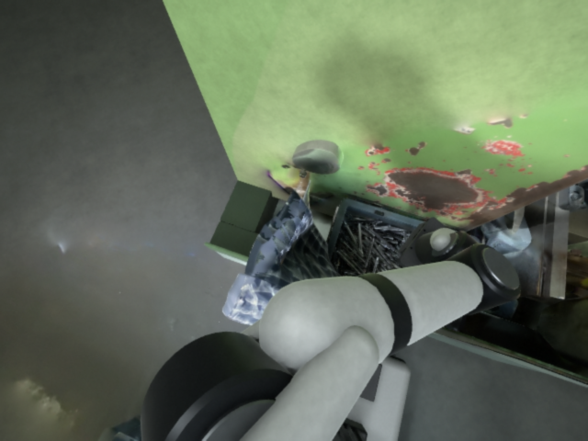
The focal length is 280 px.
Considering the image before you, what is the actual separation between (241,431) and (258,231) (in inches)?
25.04

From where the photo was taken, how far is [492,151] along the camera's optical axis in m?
0.357

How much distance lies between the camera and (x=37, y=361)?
1.364 m

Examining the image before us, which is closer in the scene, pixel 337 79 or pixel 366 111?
pixel 337 79

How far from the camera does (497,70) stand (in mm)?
263

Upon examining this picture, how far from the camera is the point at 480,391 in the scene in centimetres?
134.2

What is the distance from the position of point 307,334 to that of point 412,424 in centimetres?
154.3

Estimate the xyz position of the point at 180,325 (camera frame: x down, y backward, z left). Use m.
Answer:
(0.538, -1.420, 0.581)

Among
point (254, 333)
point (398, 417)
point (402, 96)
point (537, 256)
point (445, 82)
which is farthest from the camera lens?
point (398, 417)

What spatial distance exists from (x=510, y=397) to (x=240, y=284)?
1.641 m

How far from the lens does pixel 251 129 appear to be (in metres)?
0.502

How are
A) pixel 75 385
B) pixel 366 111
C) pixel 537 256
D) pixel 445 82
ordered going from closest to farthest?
pixel 445 82 < pixel 366 111 < pixel 537 256 < pixel 75 385

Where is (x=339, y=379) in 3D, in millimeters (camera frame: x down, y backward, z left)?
(83, -144, -24)

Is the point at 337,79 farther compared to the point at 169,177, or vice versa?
the point at 169,177

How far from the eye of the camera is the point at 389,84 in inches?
12.48

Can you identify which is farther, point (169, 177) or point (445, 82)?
point (169, 177)

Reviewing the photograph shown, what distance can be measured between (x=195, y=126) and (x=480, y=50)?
1.783m

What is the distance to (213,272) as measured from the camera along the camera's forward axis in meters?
1.502

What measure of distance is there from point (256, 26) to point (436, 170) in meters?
0.322

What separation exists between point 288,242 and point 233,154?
30.0cm

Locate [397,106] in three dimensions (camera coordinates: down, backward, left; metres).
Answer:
(-0.141, -0.342, -0.127)

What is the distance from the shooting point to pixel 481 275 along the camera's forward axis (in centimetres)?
27.2

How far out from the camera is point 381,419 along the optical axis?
113.8 cm
